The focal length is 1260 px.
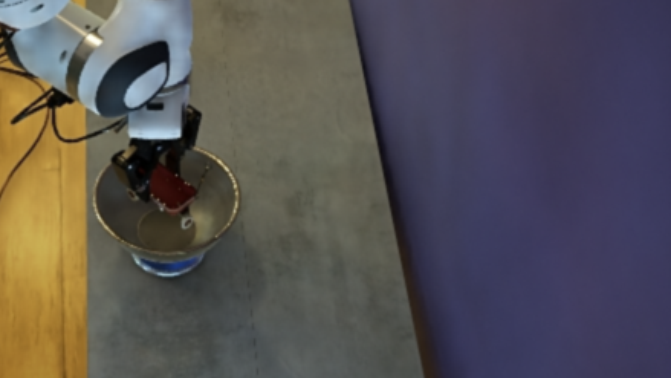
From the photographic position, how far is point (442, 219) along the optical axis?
1.664 meters

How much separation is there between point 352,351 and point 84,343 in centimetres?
100.3

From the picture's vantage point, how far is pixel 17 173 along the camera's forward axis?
2.815 m

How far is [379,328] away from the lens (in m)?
1.729

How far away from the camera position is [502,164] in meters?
1.402

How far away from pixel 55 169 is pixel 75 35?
1.483m

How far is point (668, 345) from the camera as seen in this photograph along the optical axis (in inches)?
39.62

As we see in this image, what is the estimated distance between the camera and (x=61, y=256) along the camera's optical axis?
2.680 meters

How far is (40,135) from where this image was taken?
9.449ft

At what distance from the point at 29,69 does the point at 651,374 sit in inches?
30.88

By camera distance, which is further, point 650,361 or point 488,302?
point 488,302

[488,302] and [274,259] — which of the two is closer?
[488,302]

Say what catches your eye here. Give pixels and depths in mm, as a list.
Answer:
- red toy wagon [164, 187]: 1694 mm

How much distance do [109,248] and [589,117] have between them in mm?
844

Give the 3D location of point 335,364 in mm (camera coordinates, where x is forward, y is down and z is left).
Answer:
(1682, 235, 0)

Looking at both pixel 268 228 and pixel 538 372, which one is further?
pixel 268 228

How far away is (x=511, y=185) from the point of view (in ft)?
4.509

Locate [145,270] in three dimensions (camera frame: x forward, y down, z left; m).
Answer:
(1.747, 0.113, 0.264)
